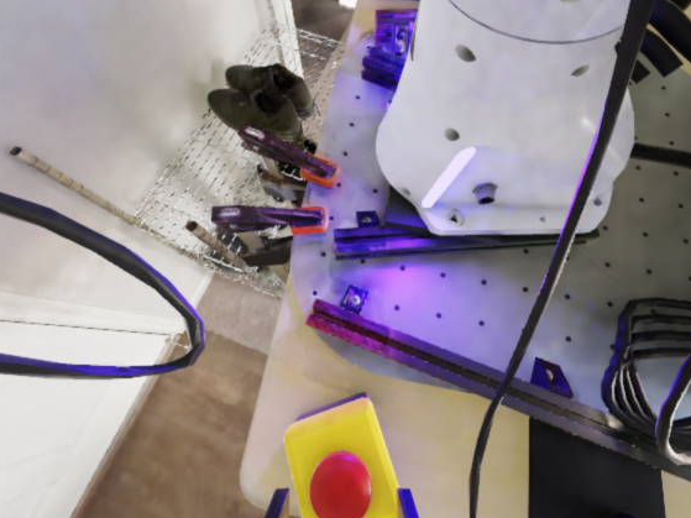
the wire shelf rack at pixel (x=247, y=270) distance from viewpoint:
77.5 centimetres
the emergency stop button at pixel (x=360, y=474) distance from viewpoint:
16.4 centimetres
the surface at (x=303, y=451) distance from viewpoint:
19.0 centimetres
